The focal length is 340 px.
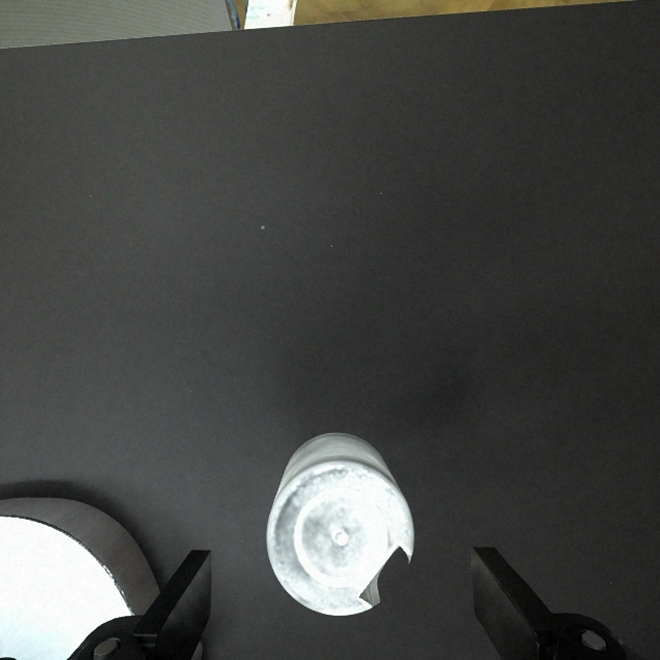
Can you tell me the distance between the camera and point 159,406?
0.187m

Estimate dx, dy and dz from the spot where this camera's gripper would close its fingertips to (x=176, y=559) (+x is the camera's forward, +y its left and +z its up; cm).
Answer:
(5.3, 8.5, -3.6)

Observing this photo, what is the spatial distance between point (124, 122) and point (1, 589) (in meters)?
0.248

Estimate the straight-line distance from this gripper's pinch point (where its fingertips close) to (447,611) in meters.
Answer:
0.098

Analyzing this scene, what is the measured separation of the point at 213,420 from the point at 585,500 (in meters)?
0.204

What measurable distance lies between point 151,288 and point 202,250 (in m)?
0.036

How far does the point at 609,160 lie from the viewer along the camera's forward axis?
0.202 meters

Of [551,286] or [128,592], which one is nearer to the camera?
[128,592]

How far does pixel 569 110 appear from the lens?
0.204 metres

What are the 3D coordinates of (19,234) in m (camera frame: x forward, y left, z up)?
(0.196, 0.178, 0.055)

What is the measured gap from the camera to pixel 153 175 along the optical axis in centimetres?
20.0

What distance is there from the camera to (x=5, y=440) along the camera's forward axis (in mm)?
185

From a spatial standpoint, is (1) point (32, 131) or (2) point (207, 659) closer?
(2) point (207, 659)

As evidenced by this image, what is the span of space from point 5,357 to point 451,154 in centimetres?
27.7

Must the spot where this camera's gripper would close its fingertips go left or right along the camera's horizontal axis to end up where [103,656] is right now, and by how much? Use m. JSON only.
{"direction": "left", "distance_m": 0.050}

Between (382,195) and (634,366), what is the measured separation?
0.559 ft

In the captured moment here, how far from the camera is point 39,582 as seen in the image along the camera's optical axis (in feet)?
0.519

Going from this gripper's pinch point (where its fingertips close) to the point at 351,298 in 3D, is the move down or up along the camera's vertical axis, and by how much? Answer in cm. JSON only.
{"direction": "up", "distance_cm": 10.2}

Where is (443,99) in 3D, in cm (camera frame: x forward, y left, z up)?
(20.5, -6.8, 13.8)

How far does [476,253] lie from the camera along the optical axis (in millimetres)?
196

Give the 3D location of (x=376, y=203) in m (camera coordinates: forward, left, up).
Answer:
(0.199, -0.027, 0.073)

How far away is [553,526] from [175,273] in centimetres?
24.7

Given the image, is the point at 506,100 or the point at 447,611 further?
the point at 506,100

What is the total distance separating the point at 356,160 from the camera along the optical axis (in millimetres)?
201

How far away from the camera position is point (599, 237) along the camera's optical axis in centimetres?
19.7
